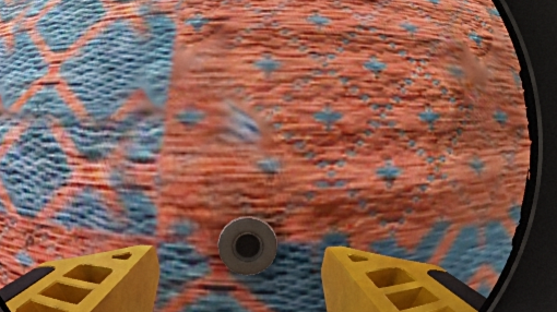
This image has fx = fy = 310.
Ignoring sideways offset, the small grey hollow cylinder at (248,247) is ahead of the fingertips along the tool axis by 23 mm.
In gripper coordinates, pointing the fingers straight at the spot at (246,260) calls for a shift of 3 mm right and 15 mm down.
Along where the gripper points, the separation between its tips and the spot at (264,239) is 18 mm.
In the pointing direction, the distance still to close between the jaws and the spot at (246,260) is 15 mm.
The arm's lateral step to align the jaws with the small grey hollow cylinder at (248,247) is 4 mm right.
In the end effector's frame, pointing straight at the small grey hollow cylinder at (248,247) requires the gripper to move down.
